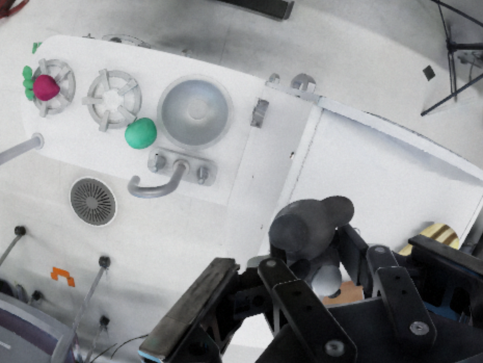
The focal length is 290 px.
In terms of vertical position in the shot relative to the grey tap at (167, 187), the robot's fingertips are further down.
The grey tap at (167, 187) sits 50 cm from the camera.
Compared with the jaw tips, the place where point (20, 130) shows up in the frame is higher.
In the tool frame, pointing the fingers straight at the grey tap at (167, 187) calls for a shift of 18 cm to the left and 6 cm down.
